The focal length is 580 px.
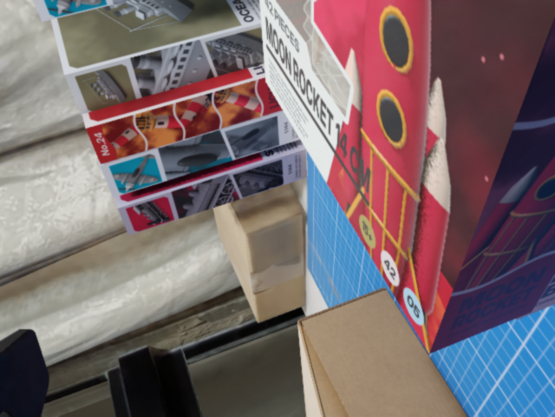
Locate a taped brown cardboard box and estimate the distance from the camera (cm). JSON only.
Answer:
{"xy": [268, 239], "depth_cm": 62.3}

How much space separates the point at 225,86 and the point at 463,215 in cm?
34.7

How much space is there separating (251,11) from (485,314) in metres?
0.347

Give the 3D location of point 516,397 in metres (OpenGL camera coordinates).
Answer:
(0.125, -0.099, -0.302)

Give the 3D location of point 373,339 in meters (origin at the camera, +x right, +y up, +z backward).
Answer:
(0.068, -0.093, -0.411)

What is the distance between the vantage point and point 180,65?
44.8cm

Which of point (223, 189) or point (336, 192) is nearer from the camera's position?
point (336, 192)

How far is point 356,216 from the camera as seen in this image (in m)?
0.214

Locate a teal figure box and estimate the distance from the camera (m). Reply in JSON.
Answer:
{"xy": [209, 143], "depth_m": 0.494}

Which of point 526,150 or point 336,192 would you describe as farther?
point 336,192

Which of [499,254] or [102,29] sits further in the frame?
[102,29]

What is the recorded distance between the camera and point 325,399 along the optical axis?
38.7 centimetres

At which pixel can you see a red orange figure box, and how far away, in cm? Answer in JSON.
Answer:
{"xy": [167, 116], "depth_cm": 45.7}

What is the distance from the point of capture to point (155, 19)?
45.7cm

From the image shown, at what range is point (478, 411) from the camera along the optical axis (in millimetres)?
353

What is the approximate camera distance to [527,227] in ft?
0.476

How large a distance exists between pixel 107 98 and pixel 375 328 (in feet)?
0.877

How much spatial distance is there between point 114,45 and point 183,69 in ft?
0.177

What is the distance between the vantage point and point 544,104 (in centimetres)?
10.8

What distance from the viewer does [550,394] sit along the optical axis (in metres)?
0.271
